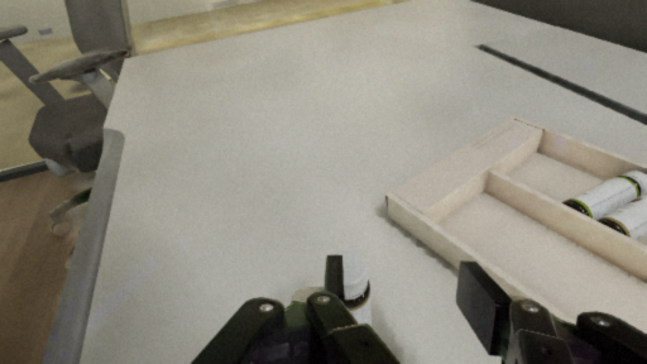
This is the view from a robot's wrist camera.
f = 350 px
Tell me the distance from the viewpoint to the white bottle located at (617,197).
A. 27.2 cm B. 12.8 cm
A
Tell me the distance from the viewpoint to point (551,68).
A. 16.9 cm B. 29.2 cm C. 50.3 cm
C
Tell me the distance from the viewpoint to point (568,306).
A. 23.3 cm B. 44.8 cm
A
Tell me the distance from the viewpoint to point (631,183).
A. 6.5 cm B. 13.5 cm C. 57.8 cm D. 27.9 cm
D
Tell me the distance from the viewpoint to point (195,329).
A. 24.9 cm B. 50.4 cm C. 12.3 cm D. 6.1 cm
A
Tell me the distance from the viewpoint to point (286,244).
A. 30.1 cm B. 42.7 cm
A
